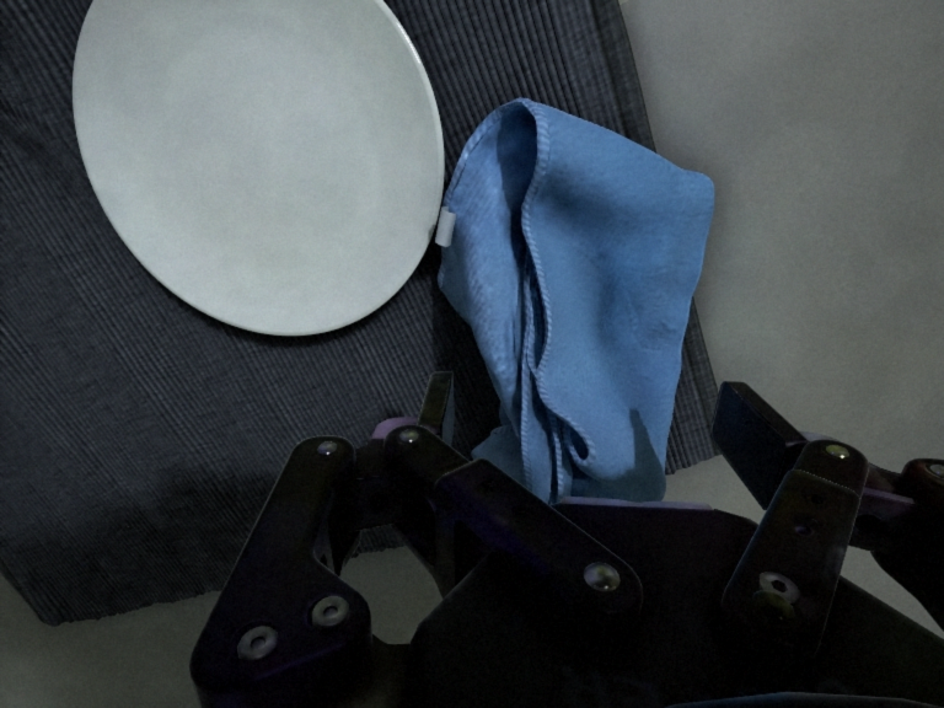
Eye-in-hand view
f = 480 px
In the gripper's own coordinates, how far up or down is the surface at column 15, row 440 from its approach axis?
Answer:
down: 6.5 centimeters
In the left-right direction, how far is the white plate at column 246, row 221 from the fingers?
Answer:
left: 13.0 centimeters
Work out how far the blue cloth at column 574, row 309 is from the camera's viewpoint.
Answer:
approximately 17.7 centimeters
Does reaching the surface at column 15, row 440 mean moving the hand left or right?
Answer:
left
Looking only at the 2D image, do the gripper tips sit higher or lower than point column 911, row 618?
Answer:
higher
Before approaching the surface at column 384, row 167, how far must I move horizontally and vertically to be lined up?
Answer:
left: 7.2 centimeters; up: 7.0 centimeters
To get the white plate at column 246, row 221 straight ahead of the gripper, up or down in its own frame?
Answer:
up
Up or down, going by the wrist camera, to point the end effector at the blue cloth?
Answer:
up
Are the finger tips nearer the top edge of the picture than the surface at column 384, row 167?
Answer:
no
